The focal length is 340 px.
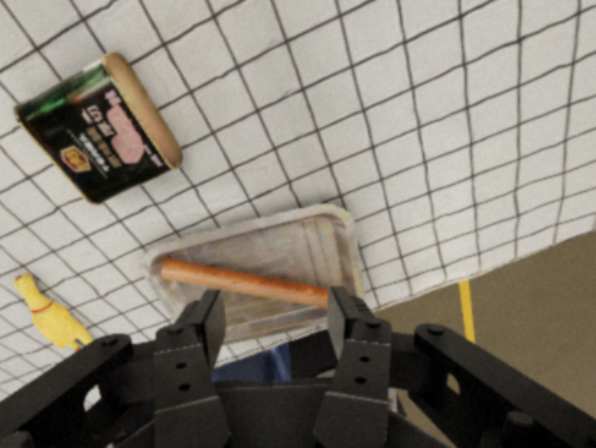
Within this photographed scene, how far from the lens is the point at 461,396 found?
8.4cm

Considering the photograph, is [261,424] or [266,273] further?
[266,273]

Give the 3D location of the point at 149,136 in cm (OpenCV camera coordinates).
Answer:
(-12.4, -6.6, 29.6)

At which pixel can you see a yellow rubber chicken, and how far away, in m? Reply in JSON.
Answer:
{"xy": [51, 315], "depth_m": 0.411}

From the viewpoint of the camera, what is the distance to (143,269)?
0.40 m

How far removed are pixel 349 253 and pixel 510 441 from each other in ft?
1.13

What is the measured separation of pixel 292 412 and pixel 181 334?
0.163ft

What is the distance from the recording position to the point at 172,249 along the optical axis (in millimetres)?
385

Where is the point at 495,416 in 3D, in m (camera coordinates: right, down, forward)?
(0.046, 0.046, 0.074)

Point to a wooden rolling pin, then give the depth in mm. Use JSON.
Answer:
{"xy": [195, 273], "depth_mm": 395}

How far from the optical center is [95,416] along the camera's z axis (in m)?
0.09

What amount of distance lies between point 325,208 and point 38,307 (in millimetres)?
371

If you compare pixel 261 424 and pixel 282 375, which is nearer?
pixel 261 424

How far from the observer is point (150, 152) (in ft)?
0.99

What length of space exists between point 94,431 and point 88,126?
0.27 m

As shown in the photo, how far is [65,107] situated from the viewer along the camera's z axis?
28.1 cm

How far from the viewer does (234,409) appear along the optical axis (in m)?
0.07

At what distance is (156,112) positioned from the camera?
0.33 m

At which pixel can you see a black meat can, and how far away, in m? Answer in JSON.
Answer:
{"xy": [78, 129], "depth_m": 0.289}

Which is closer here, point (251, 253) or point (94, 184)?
point (94, 184)
